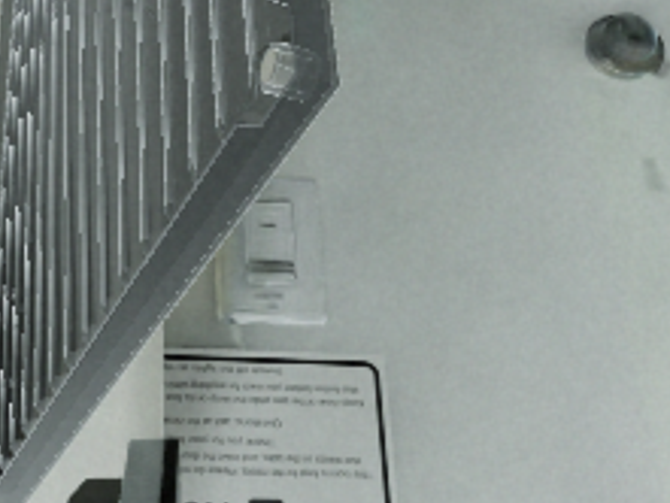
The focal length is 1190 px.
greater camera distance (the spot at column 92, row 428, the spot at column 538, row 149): the spot at column 538, row 149
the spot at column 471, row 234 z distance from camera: 0.84 m
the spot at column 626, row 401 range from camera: 0.79 m
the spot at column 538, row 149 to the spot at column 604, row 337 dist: 0.16 m
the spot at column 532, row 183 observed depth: 0.88 m
